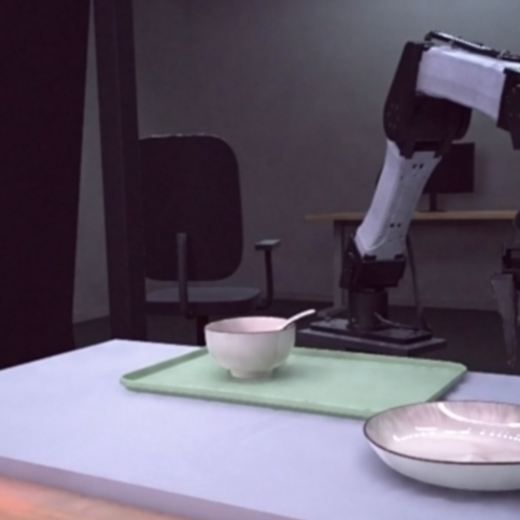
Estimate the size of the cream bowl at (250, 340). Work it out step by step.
True span ~ 10.8 cm
Edge pixels: (208, 347), (293, 347)
Apparent span = 293 - 208 = 85 px
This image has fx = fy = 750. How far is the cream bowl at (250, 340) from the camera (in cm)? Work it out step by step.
Depth = focal length * true span / apparent span = 750 * 10.8 / 85 = 95.3 cm
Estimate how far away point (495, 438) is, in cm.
68.3
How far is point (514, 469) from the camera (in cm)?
55.2
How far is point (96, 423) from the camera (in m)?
0.79
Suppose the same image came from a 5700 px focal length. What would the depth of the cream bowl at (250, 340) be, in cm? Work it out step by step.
Depth = focal length * true span / apparent span = 5700 * 10.8 / 85 = 724.2 cm
